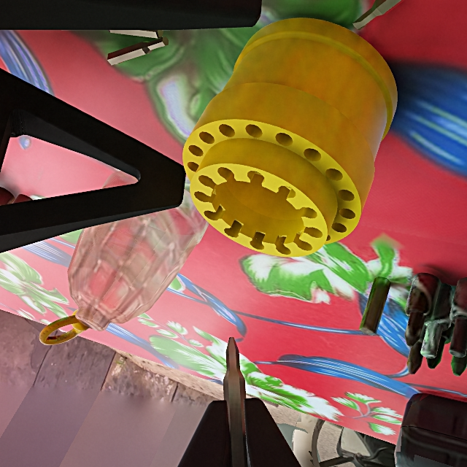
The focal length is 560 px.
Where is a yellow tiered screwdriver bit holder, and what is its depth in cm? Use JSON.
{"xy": [284, 101], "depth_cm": 13.2}
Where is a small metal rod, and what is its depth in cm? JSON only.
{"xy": [360, 23], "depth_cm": 14.2}
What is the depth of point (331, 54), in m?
0.143
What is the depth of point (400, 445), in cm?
31.8
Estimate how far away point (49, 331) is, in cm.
24.5
